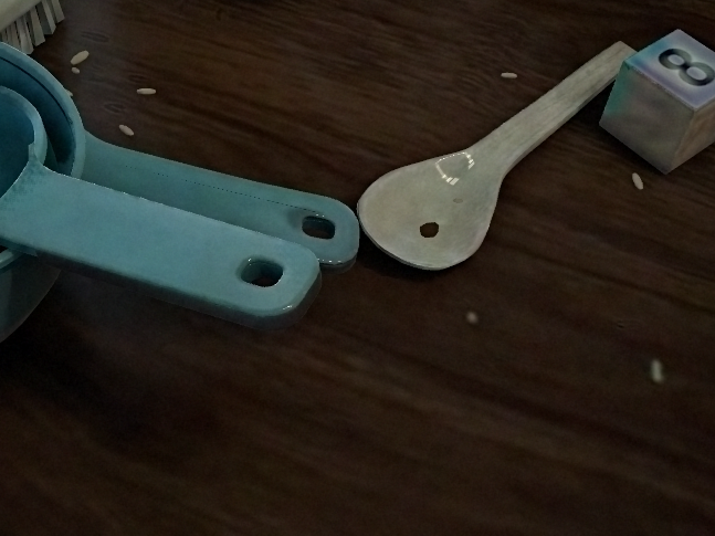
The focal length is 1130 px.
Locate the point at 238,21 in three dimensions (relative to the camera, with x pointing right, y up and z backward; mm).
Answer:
(-42, 86, -397)

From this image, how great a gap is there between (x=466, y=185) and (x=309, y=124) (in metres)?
0.06

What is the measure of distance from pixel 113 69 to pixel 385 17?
10.0cm

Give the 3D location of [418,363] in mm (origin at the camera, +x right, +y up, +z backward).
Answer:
(17, -26, -311)

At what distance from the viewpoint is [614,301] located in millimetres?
335

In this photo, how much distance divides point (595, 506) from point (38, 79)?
0.18 m

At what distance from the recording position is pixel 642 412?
310 mm

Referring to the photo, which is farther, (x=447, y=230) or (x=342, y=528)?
(x=447, y=230)

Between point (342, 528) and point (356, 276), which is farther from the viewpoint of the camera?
point (356, 276)

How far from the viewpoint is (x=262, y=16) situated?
40.1 centimetres

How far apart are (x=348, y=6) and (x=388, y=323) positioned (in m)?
0.14

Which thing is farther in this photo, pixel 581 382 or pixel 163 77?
pixel 163 77

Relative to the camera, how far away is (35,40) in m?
0.37

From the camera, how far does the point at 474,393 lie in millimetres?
307

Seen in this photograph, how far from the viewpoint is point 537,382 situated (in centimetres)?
31.2

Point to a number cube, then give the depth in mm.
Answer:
(665,102), 357 mm

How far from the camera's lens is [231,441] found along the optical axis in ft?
0.94

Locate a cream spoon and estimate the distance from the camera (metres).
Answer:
[382, 206], 0.340 metres

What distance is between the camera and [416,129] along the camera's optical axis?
372mm
